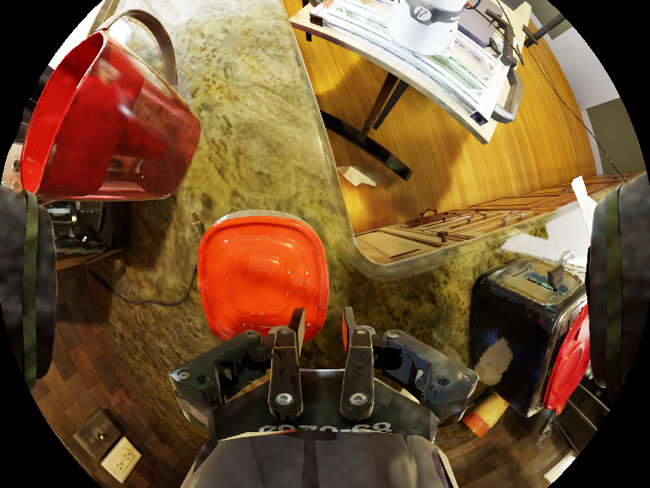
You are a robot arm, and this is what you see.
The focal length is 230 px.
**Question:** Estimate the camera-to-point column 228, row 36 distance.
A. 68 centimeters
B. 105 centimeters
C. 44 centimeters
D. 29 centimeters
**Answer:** D. 29 centimeters

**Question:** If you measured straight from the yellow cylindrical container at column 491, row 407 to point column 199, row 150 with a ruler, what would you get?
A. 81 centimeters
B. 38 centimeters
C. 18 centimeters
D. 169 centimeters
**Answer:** A. 81 centimeters

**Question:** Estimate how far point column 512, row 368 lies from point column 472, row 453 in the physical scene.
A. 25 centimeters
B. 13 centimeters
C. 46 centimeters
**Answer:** C. 46 centimeters

